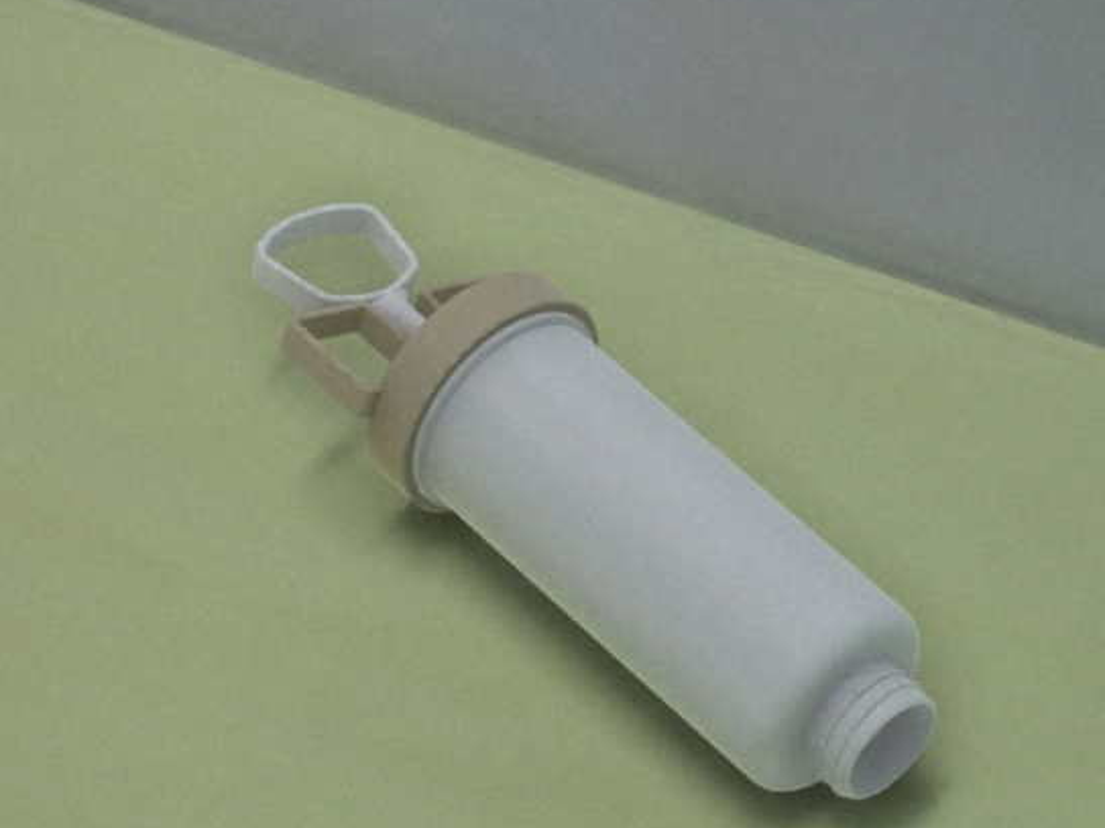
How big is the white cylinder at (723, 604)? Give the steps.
Actual size: about 11.5 cm
Edge pixels: (457, 368), (907, 767)
Size in pixels = sqrt((907 - 457)^2 + (767 - 368)^2) = 601 px
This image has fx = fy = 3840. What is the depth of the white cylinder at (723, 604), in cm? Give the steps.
Depth = focal length * actual size / size in pixels = 3840 * 11.5 / 601 = 73.5 cm
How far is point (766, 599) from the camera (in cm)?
69.9
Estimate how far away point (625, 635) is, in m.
0.717
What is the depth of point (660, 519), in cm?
71.3
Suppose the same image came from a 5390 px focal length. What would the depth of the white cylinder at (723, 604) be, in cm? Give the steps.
Depth = focal length * actual size / size in pixels = 5390 * 11.5 / 601 = 103.1 cm
